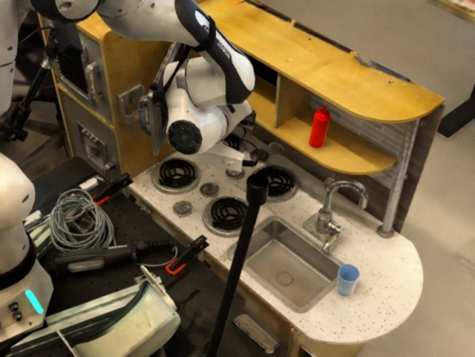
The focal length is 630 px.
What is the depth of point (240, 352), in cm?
171.2
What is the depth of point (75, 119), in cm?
173.5
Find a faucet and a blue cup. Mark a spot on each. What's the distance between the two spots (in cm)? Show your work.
Faucet: pixel (328, 204), depth ≈ 149.1 cm
Blue cup: pixel (350, 273), depth ≈ 144.1 cm
Offset in the image plane ≈ 16.2 cm
Depth offset = 149.1 − 144.1 = 5.0 cm
Total distance = √(offset in the image plane² + depth offset²) = √(16.2² + 5.0²) = 17.0 cm
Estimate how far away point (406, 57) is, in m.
3.097
